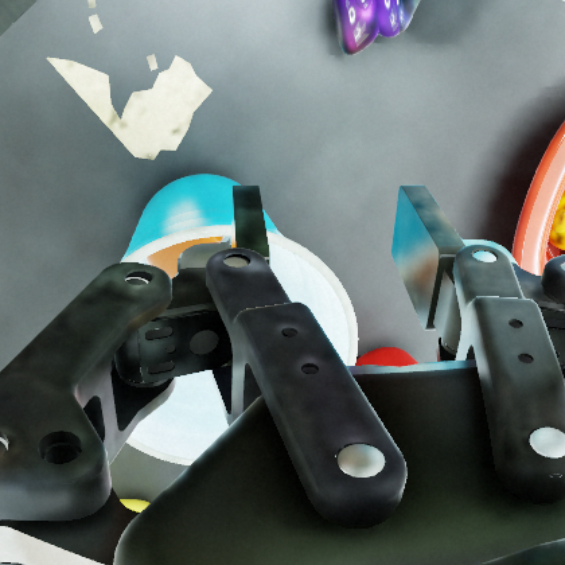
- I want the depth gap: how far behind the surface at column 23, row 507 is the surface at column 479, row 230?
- 0.277 m.
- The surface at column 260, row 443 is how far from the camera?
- 0.089 m.
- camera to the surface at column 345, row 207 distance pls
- 0.334 m.
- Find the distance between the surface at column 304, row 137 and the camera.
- 0.314 m.
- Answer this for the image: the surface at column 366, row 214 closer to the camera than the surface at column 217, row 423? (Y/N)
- N.
